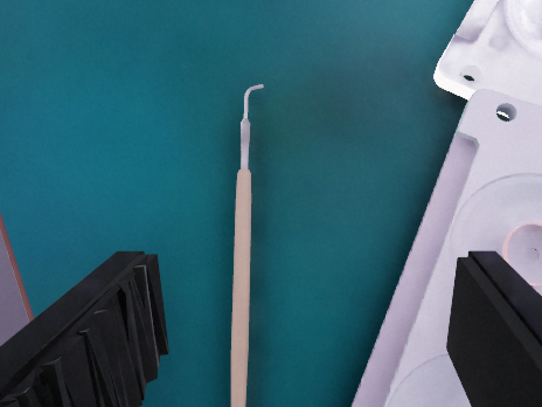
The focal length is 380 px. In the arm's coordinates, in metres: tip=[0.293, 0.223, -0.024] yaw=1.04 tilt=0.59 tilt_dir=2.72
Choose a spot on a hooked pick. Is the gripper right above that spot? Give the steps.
Hooked pick: pixel (238, 401)
Spot straight below the gripper: (321, 303)
Error right in the picture ~ -0.026 m
Error up in the picture ~ -0.030 m
Picture right, in the arm's axes = (cos(yaw), sin(yaw)) = (cos(1.04), sin(1.04)) = (0.506, 0.862)
Picture up, in the arm's axes = (-sin(yaw), cos(yaw)) = (-0.862, 0.506)
Move = error right * picture right + error up * picture up = -0.026 * (0.506, 0.862) + (-0.030) * (-0.862, 0.506) = (0.013, -0.038) m
New position = tip + move = (0.293, 0.223) + (0.013, -0.038) = (0.306, 0.185) m
Distance to move = sqrt(0.013**2 + (-0.038)**2) = 0.040 m
Lined up (within 0.02 m)? 0.040 >= 0.02, so no
